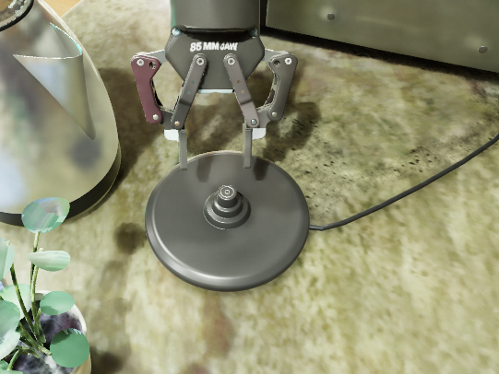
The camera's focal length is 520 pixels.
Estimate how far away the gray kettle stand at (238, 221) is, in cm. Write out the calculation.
Physical size ~ 15.8 cm
Opposite edges: (145, 221), (309, 221)
Size in pixels = 309 - 145 = 164 px
Distance from the camera = focal length * physical size / size in pixels = 520 * 15.8 / 164 = 50.1 cm
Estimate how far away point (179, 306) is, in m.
0.461
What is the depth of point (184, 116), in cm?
45.1
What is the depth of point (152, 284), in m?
0.474
